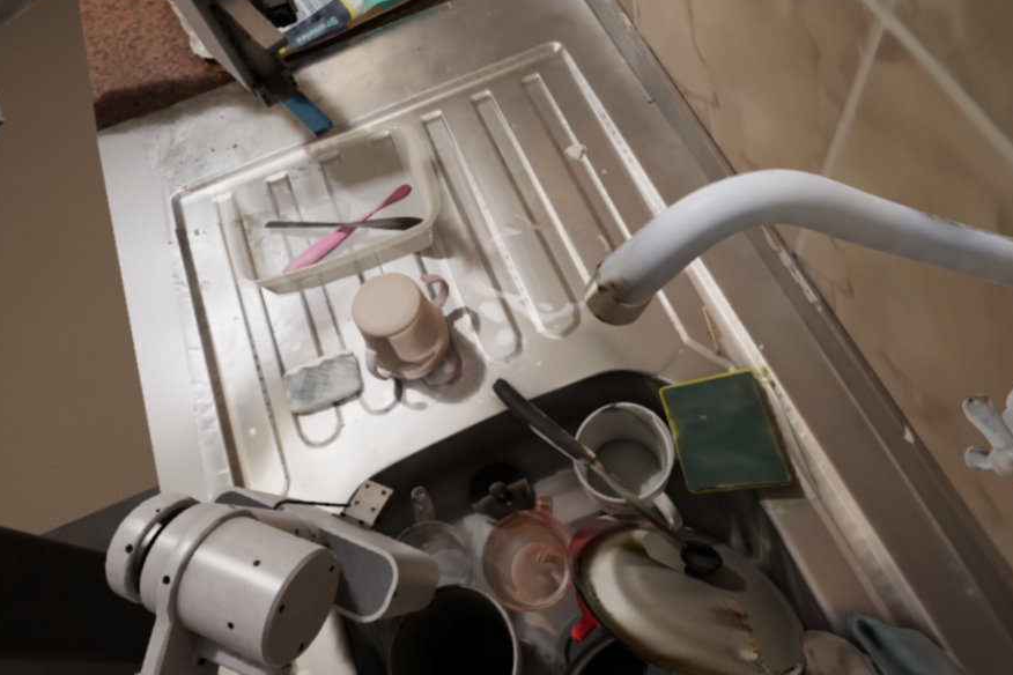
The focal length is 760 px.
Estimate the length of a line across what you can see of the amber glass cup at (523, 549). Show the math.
Real size: about 8.9 cm
Endpoints: (506, 516), (552, 606)
Size in the image = sqrt((552 - 506)^2 + (606 - 516)^2) = 101 px
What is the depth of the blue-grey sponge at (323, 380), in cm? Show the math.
Real size: about 7.4 cm
Endpoints: (286, 395), (357, 368)
Size in the image = sqrt((357 - 286)^2 + (395 - 368)^2) = 76 px
Distance = focal length * real size / size in the image = 760 * 7.4 / 76 = 74.0 cm
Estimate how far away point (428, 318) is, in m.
0.707
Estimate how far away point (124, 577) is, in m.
0.384
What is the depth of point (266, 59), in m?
0.737
